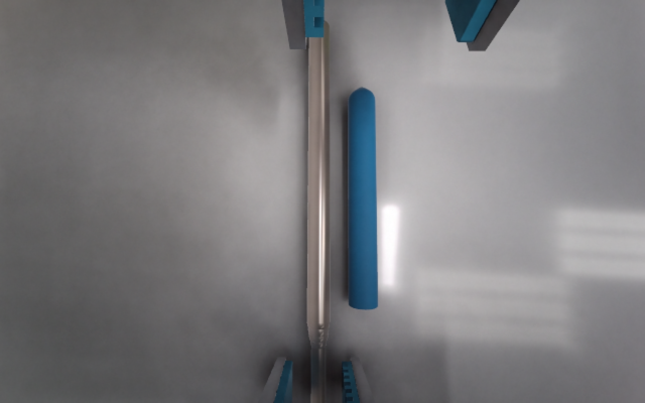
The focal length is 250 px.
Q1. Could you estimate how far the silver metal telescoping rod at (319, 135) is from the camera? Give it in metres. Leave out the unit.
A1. 0.11

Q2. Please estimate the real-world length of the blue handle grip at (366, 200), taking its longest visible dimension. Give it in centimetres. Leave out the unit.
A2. 9

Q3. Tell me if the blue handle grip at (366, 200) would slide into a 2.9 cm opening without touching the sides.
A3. yes

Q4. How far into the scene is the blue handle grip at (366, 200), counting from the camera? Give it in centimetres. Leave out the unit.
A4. 10

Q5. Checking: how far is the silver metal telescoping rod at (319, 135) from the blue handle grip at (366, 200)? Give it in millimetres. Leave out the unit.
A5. 35

